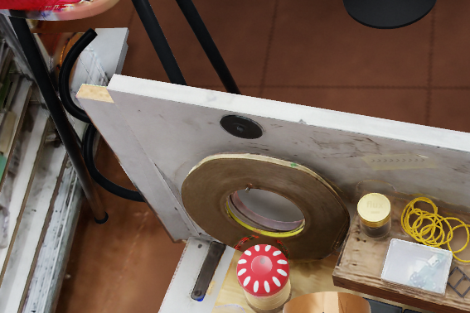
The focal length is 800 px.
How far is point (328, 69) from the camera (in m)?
1.964
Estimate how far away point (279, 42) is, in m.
2.041
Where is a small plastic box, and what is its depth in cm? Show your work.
Location: (402, 260)
Edges: (385, 259), (448, 274)
Apparent size = √((448 − 385)² + (274 − 259)²) = 65 px
Physical size ≈ 5.2 cm
Distance from the camera = focal length × physical size ÷ apparent size = 800 × 5.2 ÷ 65 = 64.0 cm
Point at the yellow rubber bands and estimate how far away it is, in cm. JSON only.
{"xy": [423, 199], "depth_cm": 69.5}
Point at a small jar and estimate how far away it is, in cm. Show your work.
Location: (386, 228)
Edges: (361, 229), (390, 227)
Apparent size = √((390 − 361)² + (229 − 227)²) = 29 px
Physical size ≈ 2.4 cm
Distance from the camera = focal length × physical size ÷ apparent size = 800 × 2.4 ÷ 29 = 66.2 cm
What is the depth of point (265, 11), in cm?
210.6
